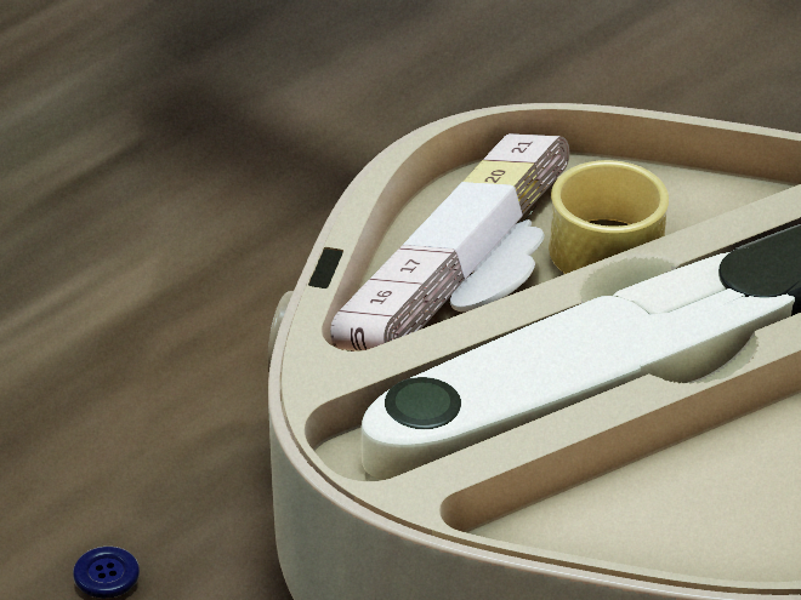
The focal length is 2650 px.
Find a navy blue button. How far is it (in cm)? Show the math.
Location: (92, 570)
Edge pixels: (72, 572), (139, 572)
Span in pixels = 139 − 72 = 67 px
True span ≈ 1.1 cm
Depth = focal length × true span ÷ span in pixels = 2650 × 1.1 ÷ 67 = 43.5 cm
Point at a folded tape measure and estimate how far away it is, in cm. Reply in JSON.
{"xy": [517, 158], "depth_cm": 46.6}
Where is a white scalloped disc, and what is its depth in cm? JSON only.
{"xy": [506, 273], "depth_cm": 44.1}
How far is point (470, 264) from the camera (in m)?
0.448
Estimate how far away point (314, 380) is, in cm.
42.0
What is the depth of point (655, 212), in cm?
44.6
